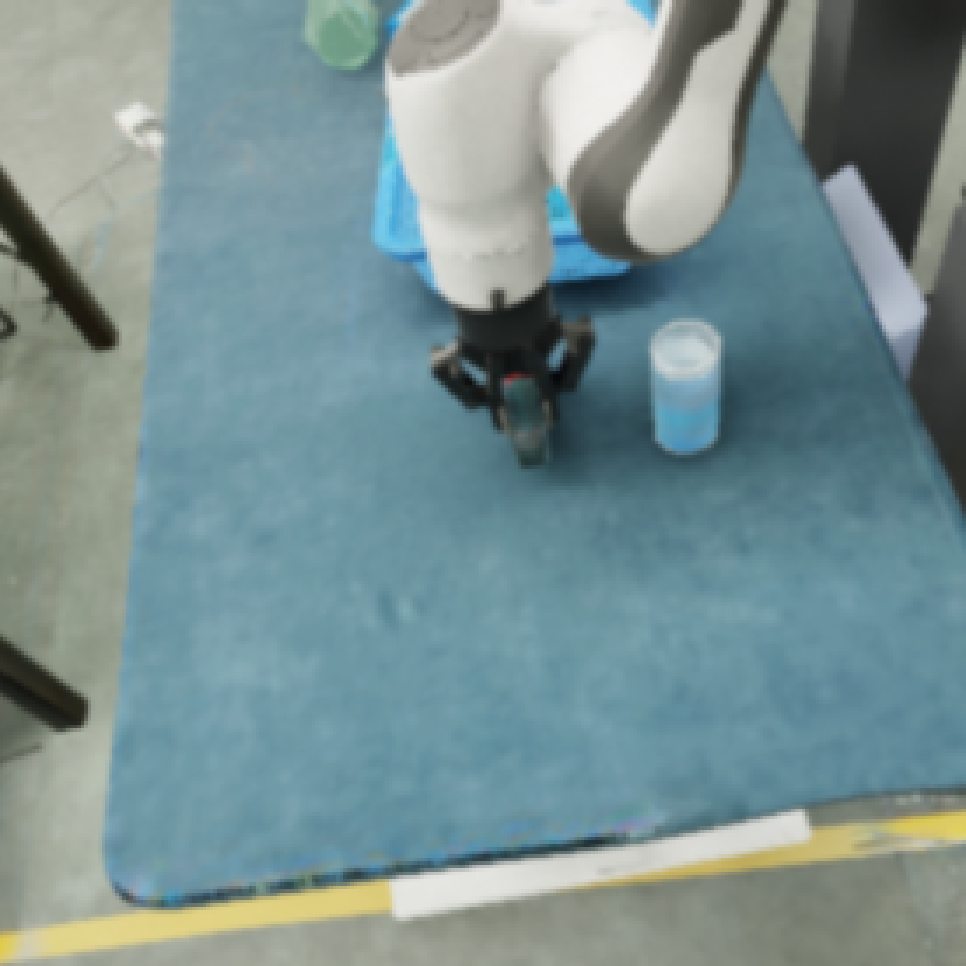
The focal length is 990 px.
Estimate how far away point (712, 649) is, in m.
0.761
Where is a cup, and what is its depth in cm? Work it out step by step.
Pixel: (677, 362)
Opposite edges: (686, 322), (686, 454)
Size in pixels = 454 - 322 = 132 px
True size ≈ 10.9 cm
Distance from the camera = focal length * true size / size in pixels = 990 * 10.9 / 132 = 81.8 cm
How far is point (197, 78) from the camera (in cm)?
126.2
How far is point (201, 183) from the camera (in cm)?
115.7
